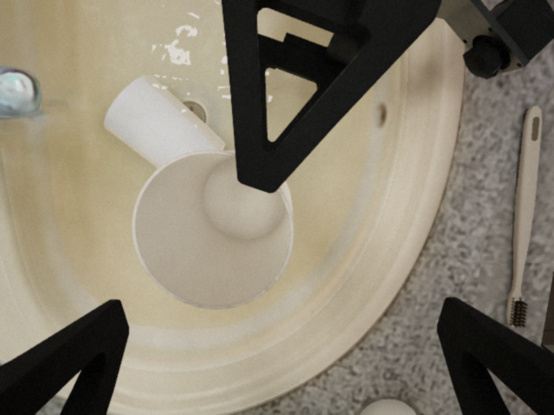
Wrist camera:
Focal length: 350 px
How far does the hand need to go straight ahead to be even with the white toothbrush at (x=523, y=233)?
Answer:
In the gripper's forward direction, the gap from the tips to the white toothbrush at (x=523, y=233) measures 15.8cm.
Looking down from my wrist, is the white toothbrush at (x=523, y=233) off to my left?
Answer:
No
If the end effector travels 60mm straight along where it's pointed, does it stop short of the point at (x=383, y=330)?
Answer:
Yes
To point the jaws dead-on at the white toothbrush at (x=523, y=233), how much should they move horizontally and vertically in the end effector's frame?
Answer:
The sideways and vertical offset from the gripper's axis to the white toothbrush at (x=523, y=233) is 19.6cm right and 7.4cm down.
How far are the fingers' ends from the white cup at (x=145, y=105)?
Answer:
The separation between the fingertips and the white cup at (x=145, y=105) measures 25.1cm.
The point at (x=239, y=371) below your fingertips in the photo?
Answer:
Yes.
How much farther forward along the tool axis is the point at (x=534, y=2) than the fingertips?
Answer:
The remaining forward travel before the fingers are even with the point at (x=534, y=2) is 9.7cm.
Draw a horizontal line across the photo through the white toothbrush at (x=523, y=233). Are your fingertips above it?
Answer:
No.
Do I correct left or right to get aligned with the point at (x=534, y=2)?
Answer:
The lateral correction needed for the point at (x=534, y=2) is to the right.
